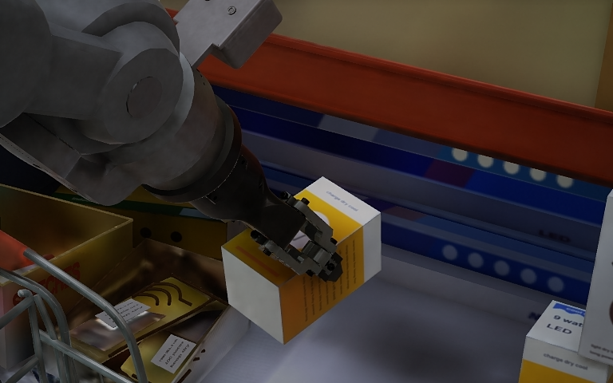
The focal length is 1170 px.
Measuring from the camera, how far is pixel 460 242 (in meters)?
1.27

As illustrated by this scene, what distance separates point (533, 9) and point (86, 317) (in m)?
0.55

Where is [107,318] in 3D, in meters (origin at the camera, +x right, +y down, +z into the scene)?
(-0.189, 0.121, 1.113)

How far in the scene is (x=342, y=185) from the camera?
1.38 metres

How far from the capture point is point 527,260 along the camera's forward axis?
1.24m

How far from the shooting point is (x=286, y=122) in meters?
1.40

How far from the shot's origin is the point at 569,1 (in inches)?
32.02

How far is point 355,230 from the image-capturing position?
2.686ft

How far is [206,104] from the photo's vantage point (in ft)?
2.10

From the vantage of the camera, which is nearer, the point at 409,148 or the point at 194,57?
the point at 194,57

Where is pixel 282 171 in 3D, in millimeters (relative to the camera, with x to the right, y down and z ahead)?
(-29, -24, 1418)

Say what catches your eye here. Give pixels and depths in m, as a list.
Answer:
- long tube light box [290, 130]: 1.398 m
- wire shopping cart [10, 262]: 0.956 m

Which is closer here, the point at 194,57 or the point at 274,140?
the point at 194,57

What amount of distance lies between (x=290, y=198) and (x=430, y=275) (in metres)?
0.55

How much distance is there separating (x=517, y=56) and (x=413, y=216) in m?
0.49

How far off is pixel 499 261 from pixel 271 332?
486 mm

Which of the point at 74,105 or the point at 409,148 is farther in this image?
the point at 409,148

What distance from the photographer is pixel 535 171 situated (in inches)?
49.75
